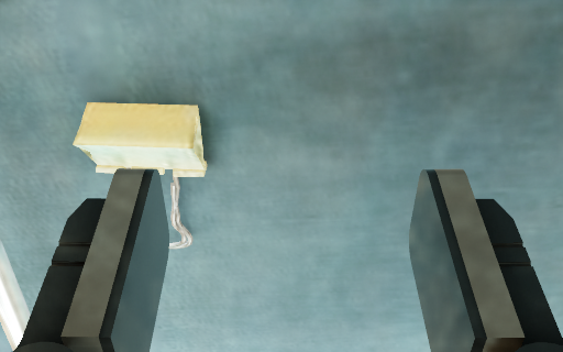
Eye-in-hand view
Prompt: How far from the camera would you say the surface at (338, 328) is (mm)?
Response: 237 millimeters

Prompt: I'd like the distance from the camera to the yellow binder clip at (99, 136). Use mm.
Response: 175 millimeters

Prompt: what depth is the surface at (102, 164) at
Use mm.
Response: 189 millimeters

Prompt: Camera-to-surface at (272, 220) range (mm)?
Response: 203 millimeters

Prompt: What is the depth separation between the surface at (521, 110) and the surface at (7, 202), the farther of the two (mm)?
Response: 48 millimeters

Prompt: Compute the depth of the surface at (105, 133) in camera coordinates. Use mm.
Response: 176 millimeters

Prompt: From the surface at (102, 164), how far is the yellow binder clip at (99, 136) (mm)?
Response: 16 millimeters

